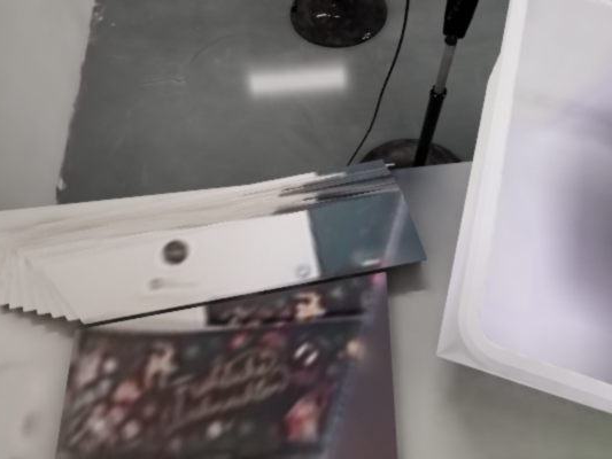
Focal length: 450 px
Input: Does point (482, 312) lie farther from the camera than point (483, 67)?
Output: No.
Input: Which is farther out, point (473, 254) or point (184, 56)? Tell me briefly.
Output: Point (184, 56) is farther.
Input: How distant is point (473, 254) from point (206, 333)? Tell me briefly.
Output: 0.7 feet or so.
Input: Estimate how far from the lens point (31, 55) is. Tell me briefly.
Output: Around 4.8 feet.
